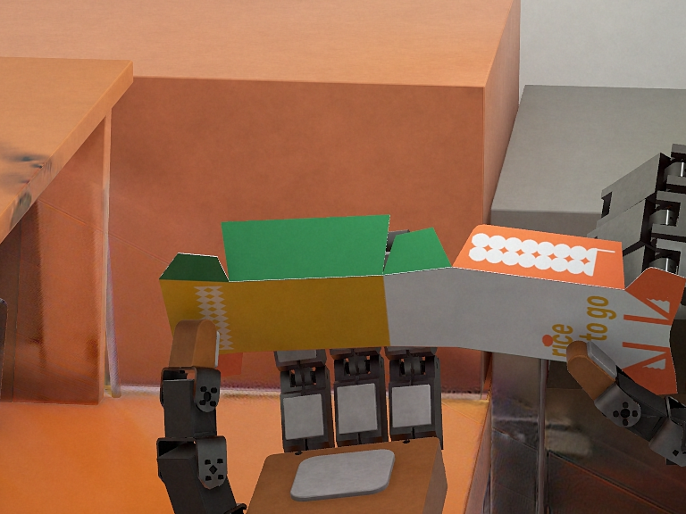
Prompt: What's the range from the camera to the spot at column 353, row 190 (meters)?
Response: 2.64 metres

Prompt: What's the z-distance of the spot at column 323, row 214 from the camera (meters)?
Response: 2.65 metres

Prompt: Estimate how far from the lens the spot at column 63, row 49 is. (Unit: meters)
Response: 2.74 metres

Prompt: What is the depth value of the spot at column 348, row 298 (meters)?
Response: 1.88 metres

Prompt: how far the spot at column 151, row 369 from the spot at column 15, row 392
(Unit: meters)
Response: 0.13 metres

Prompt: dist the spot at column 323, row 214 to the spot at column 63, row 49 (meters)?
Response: 0.30 metres

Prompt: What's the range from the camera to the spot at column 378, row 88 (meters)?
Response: 2.61 metres

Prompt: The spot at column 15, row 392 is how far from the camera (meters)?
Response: 2.67 metres

